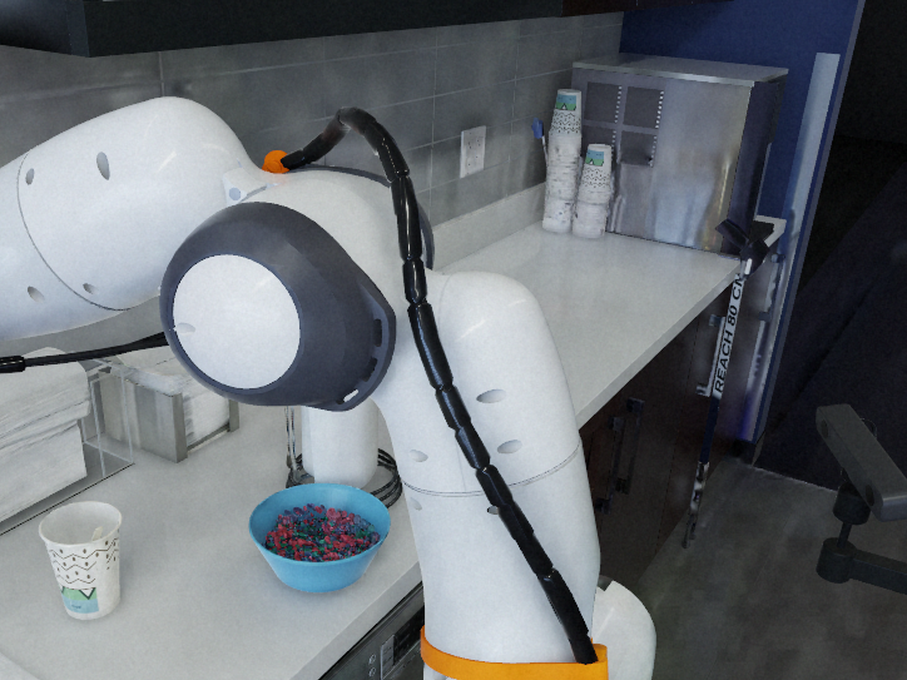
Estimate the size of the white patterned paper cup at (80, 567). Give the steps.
Actual size ~ 13.5 cm
Endpoints: (80, 502), (80, 619)
Size in pixels = 619 - 502 = 117 px
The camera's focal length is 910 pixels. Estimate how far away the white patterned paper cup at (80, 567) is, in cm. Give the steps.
Distance = focal length * actual size / size in pixels = 910 * 13.5 / 117 = 105.0 cm
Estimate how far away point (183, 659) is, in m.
1.005
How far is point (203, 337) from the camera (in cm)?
44.4
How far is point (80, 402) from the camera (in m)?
1.258
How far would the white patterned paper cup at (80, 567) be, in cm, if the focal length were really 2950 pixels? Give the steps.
Distance = focal length * actual size / size in pixels = 2950 * 13.5 / 117 = 340.4 cm
